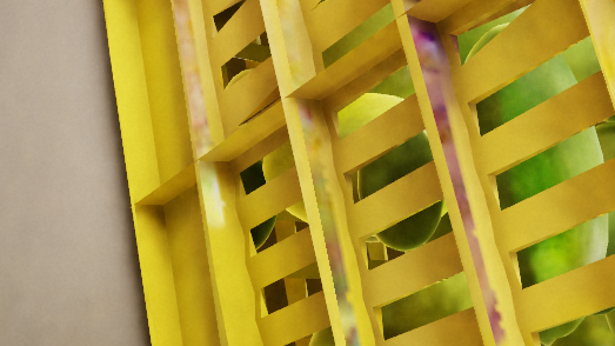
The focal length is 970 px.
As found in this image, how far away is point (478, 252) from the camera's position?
0.181m

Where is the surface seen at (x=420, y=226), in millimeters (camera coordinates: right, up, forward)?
(25, -12, 219)

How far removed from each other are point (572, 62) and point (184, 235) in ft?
0.452

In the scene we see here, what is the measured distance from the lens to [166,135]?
0.924ft

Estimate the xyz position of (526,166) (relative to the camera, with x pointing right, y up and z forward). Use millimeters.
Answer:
(44, 1, 196)

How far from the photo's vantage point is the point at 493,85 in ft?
0.618

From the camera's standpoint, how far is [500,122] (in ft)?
0.654

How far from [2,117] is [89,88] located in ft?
0.102

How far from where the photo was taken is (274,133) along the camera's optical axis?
242 mm

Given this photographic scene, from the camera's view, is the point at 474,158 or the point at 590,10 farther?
the point at 474,158

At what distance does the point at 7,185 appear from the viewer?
0.876 ft

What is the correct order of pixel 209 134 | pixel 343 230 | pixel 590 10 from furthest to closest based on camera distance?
1. pixel 209 134
2. pixel 343 230
3. pixel 590 10

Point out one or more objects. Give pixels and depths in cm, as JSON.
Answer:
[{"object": "yellow crate", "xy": [156, 95], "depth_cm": 28.7}]

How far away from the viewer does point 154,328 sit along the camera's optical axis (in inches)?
10.32

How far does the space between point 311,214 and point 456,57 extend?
0.047m

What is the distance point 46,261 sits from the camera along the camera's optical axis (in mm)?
266

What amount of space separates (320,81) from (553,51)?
58 mm

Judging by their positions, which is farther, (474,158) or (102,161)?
(102,161)
